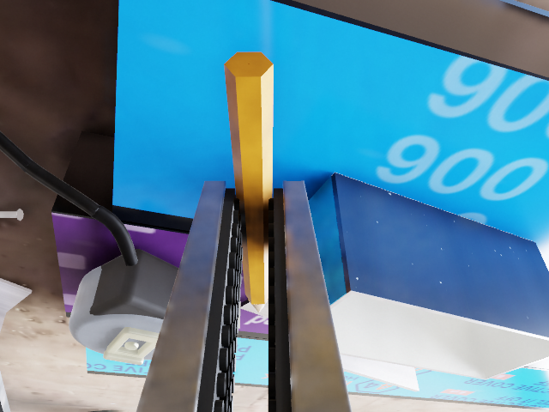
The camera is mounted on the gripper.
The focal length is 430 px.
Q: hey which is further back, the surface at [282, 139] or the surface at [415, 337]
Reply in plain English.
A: Depth comparison of the surface at [282, 139] and the surface at [415, 337]: the farther is the surface at [415, 337].
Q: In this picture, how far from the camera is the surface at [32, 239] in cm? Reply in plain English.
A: In camera coordinates, the surface at [32, 239] has a depth of 24.4 cm.
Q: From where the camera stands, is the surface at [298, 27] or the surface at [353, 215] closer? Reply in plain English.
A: Looking at the surface at [298, 27] and the surface at [353, 215], the camera sits closer to the surface at [298, 27].
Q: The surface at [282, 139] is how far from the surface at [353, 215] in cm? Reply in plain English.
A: The estimated distance from the surface at [282, 139] to the surface at [353, 215] is 3.2 cm.
